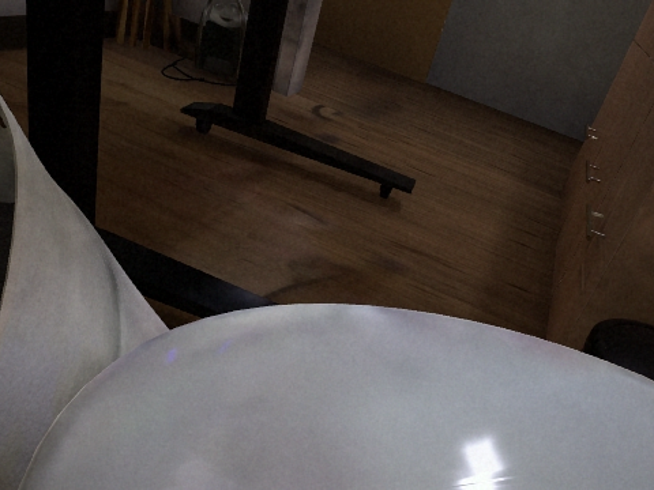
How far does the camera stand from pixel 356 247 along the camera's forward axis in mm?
1341

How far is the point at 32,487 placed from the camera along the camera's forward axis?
233 mm

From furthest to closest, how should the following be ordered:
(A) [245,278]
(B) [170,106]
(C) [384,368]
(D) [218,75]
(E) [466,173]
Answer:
(D) [218,75] → (E) [466,173] → (B) [170,106] → (A) [245,278] → (C) [384,368]

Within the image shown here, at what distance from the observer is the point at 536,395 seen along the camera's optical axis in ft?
1.108

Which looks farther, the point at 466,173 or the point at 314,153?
the point at 466,173

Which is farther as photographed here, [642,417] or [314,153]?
[314,153]

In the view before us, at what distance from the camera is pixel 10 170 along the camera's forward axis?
538 millimetres

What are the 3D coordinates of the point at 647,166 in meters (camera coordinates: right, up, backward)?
(0.541, 0.132, -0.954)

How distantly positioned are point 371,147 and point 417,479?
1728mm

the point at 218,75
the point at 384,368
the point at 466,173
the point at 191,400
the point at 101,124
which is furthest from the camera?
the point at 218,75

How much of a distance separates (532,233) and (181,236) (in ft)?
3.307

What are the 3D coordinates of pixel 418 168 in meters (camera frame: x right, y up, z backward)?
(0.300, 0.251, -1.889)

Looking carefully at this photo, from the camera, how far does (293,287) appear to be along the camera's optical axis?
1141mm

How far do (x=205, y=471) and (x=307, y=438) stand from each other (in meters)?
0.049

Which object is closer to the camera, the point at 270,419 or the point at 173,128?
the point at 270,419

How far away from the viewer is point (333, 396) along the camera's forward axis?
30.0cm

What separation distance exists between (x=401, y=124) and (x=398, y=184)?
0.791m

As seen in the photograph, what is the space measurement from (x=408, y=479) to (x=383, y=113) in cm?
215.1

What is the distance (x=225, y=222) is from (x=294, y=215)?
0.182 metres

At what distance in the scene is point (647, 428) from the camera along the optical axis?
33.7 centimetres

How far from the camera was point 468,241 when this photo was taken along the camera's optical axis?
1515mm

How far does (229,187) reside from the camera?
4.709 ft

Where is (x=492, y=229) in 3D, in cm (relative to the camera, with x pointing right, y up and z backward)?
(46.7, 4.4, -162.3)
